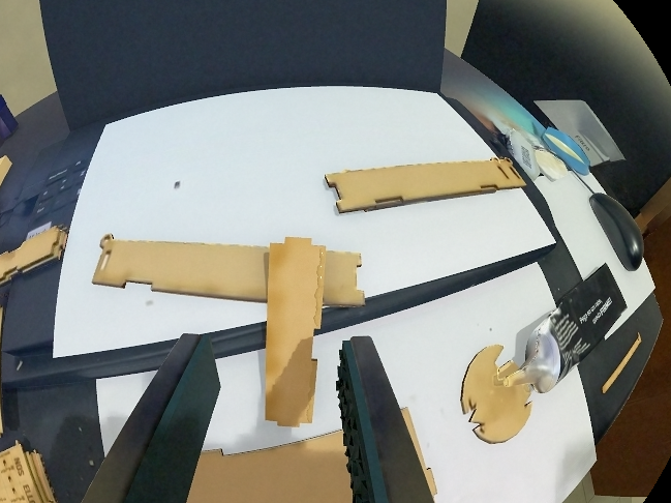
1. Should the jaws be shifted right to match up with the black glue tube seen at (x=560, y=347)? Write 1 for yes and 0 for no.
1
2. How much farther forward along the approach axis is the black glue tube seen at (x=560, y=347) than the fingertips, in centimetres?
around 2.6 cm
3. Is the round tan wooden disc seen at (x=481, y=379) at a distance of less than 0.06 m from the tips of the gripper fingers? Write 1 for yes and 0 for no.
0
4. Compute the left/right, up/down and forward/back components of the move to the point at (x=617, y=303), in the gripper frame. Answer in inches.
11.0 in to the right, 0.8 in down, 2.0 in forward
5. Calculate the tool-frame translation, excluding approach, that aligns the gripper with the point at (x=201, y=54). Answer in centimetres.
7.3 cm to the left, 15.3 cm up
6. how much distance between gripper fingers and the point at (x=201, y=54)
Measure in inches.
around 9.1 in
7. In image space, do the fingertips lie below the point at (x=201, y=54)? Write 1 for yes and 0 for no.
1
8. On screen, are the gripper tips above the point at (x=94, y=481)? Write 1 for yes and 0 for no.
1
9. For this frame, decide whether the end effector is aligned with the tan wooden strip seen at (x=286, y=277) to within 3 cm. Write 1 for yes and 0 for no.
1
